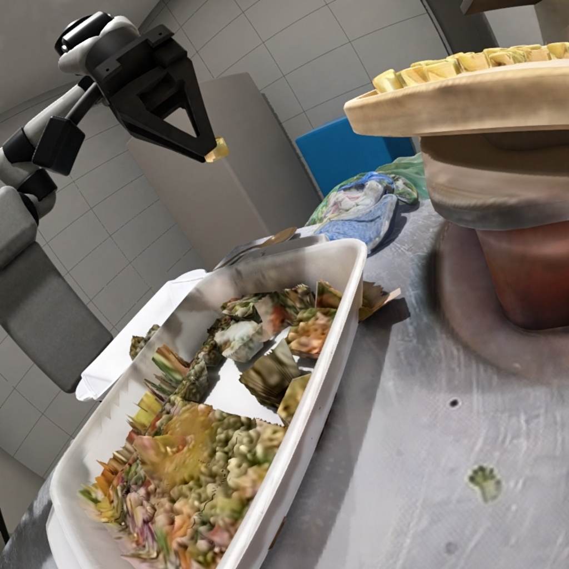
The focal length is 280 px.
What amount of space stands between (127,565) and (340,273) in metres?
0.249

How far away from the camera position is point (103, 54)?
0.138 metres

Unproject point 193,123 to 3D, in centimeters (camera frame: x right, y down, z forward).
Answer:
(-7.7, -13.7, 20.5)

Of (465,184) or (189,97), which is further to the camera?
(189,97)

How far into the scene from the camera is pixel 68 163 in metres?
0.174

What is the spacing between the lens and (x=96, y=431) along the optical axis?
0.175 m

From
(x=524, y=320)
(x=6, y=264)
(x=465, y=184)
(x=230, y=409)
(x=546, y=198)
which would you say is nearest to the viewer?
(x=546, y=198)

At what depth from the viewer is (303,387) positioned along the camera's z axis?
0.486ft

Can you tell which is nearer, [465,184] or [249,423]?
[465,184]

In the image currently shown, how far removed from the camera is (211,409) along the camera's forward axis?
175mm

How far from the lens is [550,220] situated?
6.4cm

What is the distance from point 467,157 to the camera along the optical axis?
10.6cm

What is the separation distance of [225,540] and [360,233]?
27.9 centimetres

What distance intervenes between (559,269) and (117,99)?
0.281m

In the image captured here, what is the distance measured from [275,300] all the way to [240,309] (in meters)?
0.032

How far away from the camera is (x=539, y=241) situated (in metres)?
0.081

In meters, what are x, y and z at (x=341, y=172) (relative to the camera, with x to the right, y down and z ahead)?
(0.321, -0.630, 1.493)
